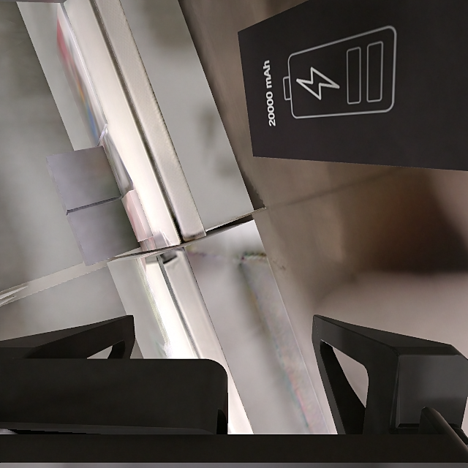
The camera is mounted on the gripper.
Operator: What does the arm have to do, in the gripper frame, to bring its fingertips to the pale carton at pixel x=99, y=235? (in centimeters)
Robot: 22.1 left, then 4.7 down, then 37.9 forward
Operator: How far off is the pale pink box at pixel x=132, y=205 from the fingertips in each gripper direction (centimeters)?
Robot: 14.9 left, then 0.9 up, then 34.0 forward
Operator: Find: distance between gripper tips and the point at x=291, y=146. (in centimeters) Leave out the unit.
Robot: 14.7
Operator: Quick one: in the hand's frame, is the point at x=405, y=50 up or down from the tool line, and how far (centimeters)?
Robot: 13.4 up
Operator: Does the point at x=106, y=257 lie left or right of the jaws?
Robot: left
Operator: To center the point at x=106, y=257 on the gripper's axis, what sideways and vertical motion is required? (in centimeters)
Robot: 21.0 left, then 8.4 down
